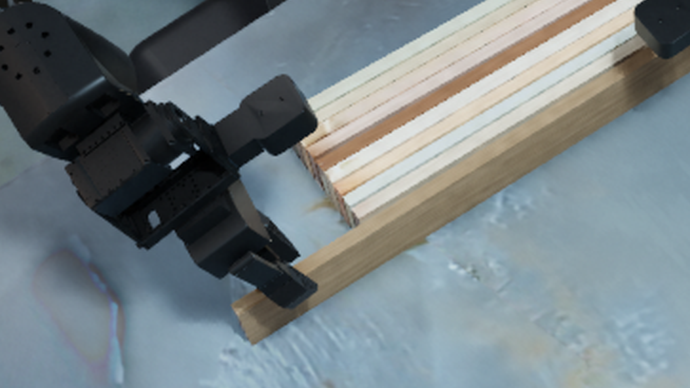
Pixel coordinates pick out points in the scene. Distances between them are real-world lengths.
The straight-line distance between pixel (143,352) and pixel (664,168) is 0.52 m.
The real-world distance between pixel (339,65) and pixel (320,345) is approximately 0.32 m.
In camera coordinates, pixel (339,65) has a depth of 1.55 m.
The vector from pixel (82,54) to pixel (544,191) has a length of 0.52 m.
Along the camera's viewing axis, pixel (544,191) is 1.43 m out.
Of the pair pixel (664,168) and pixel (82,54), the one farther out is pixel (664,168).
